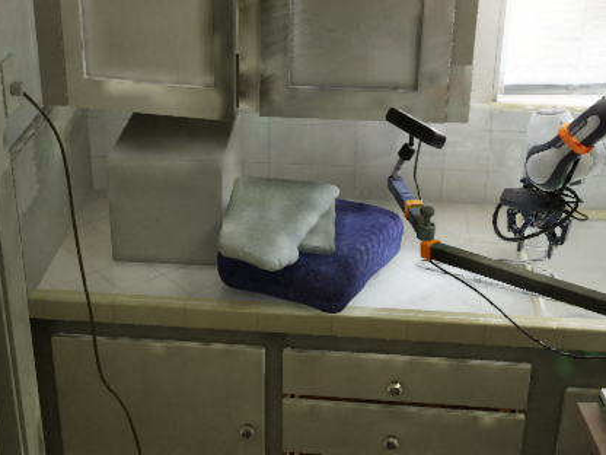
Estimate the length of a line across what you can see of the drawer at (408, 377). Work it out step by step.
Real span ≈ 51.1 cm
Edges: (282, 369), (528, 386)
Span in the image = √((528 − 282)² + (386 − 369)²) = 247 px
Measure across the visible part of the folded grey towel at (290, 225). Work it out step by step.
Real span ≈ 24.3 cm
Edges: (222, 219), (335, 229)
Span in the image = √((335 − 222)² + (229 − 219)²) = 113 px
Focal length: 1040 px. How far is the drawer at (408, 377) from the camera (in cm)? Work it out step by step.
Distance = focal length × real span / span in the image = 1040 × 51.1 / 247 = 215.2 cm
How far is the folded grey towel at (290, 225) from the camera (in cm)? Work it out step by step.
Distance = focal length × real span / span in the image = 1040 × 24.3 / 113 = 223.6 cm
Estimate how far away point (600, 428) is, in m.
1.910
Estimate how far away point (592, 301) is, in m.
1.618
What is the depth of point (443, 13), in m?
2.091
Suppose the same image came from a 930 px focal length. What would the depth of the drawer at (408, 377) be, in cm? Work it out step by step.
Distance = focal length × real span / span in the image = 930 × 51.1 / 247 = 192.4 cm
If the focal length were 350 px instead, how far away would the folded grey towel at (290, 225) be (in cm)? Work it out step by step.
Distance = focal length × real span / span in the image = 350 × 24.3 / 113 = 75.3 cm
